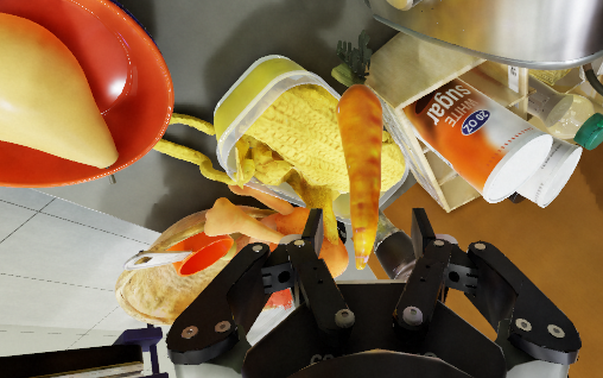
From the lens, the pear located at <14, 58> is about 18.2 centimetres away.
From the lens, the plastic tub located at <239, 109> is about 27.0 centimetres away.
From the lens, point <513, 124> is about 23.8 centimetres away.
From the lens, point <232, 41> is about 27.5 centimetres away.
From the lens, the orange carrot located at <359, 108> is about 23.9 centimetres away.
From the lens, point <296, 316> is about 12.4 centimetres away.
